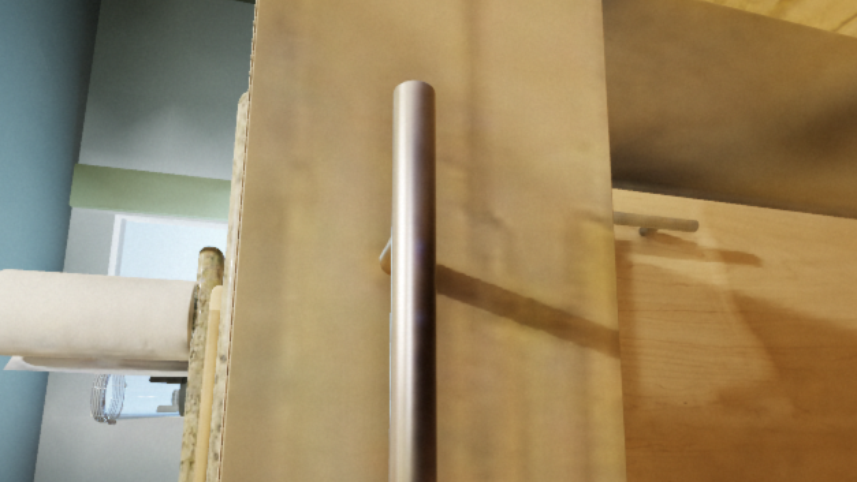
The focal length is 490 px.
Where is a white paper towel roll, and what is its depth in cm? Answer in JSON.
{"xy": [116, 327], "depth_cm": 75.6}
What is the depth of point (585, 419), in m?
0.149
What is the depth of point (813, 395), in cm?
50.6
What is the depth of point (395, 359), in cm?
10.9
